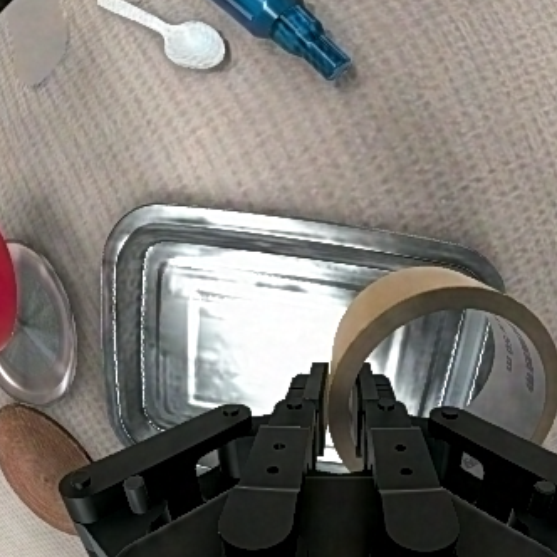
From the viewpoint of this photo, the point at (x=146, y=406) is 10.7 in away.
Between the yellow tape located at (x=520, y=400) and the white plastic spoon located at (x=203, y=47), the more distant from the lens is the white plastic spoon.
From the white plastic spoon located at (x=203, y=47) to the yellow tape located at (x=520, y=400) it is 10.8 in.
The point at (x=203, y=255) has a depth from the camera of 9.7 in.
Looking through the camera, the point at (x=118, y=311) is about 9.7 in away.
